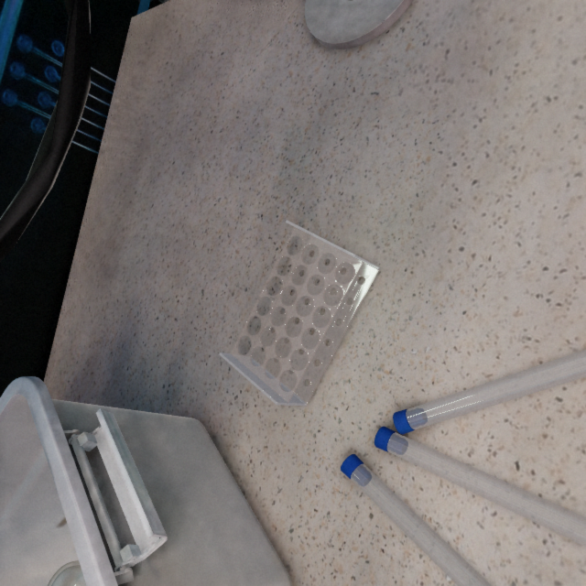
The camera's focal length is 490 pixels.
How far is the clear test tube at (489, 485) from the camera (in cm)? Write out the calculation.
Real size ≈ 1.4 cm
Opposite edges: (484, 498), (494, 477)
Size in pixels = sqrt((494 - 484)^2 + (498 - 477)^2) = 23 px
Distance = focal length * real size / size in pixels = 490 * 1.4 / 23 = 29.8 cm
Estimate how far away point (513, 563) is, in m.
0.29
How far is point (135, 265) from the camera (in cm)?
59.4
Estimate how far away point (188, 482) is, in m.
0.38
